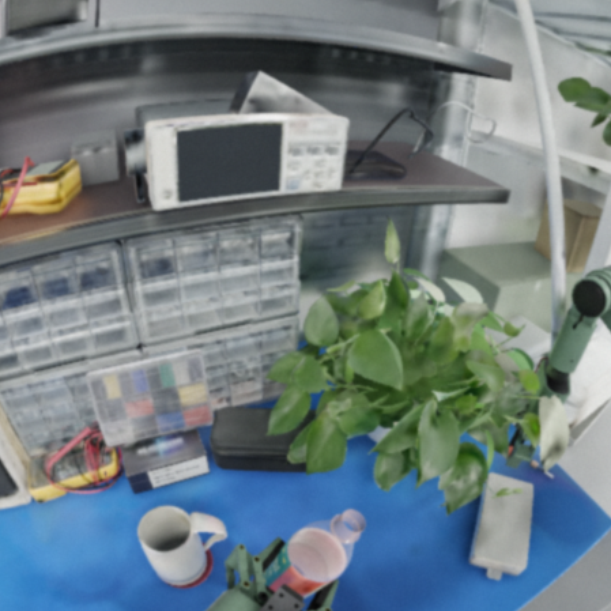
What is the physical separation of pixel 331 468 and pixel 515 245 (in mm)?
905

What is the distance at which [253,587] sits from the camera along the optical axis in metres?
0.323

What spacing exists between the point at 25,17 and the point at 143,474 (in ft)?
2.146

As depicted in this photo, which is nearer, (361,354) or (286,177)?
(286,177)

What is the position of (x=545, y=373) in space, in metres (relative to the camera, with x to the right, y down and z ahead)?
(0.353, 0.096, 0.536)

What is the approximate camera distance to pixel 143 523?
18.37 inches

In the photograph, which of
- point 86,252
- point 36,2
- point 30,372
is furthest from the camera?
point 30,372

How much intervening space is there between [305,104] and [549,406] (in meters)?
0.461

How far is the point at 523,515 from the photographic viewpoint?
1.817 ft

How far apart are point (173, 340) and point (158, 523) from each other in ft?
0.962

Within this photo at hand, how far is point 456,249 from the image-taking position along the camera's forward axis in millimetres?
1027

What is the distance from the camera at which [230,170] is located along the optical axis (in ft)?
1.305

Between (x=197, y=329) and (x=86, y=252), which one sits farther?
(x=197, y=329)

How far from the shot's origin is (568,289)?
101.3 cm

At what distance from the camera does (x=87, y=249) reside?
0.532 m

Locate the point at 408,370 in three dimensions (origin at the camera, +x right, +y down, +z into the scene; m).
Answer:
(0.158, 0.099, 0.614)

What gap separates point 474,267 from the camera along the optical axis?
942mm
